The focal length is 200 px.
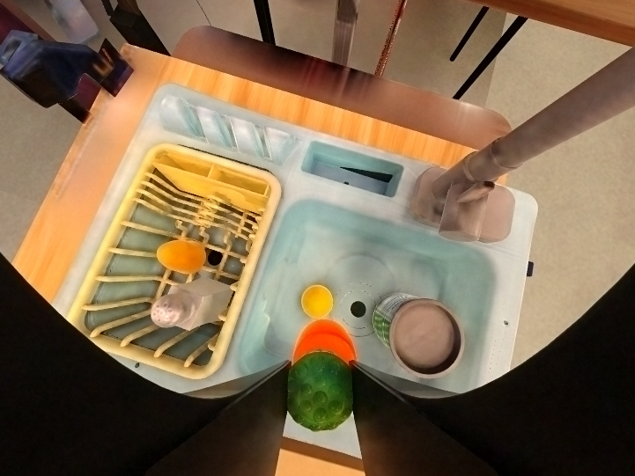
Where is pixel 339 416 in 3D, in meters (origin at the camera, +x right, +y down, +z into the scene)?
(0.010, 0.076, 0.085)

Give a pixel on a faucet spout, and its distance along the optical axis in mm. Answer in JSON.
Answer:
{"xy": [510, 153], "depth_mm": 115}

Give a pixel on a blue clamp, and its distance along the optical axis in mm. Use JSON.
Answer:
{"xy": [40, 71], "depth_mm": 228}

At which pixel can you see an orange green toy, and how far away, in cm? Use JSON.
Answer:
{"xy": [310, 369], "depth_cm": 8.7}

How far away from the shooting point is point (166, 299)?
0.498ft

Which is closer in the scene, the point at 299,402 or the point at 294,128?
the point at 299,402

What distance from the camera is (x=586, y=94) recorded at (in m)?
0.081

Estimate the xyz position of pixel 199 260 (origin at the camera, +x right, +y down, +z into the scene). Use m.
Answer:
(-0.127, 0.024, 0.220)

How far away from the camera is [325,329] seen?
0.364 feet

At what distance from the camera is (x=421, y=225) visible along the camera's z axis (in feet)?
0.621

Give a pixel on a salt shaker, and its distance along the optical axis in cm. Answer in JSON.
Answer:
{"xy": [198, 309], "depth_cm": 16.9}

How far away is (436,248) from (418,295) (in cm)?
6.0

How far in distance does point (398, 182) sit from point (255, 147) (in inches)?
5.38

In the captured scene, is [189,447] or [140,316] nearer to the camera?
[189,447]

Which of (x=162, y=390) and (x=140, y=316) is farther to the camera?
(x=140, y=316)

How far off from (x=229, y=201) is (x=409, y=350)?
22.7 cm

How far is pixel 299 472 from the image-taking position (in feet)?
0.893

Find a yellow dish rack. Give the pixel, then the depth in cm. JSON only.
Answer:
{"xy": [207, 173], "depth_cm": 21.8}

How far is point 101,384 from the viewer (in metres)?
0.017

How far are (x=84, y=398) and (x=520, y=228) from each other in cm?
27.4

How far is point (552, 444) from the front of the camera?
0.62 inches

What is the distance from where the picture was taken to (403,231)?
0.661 feet
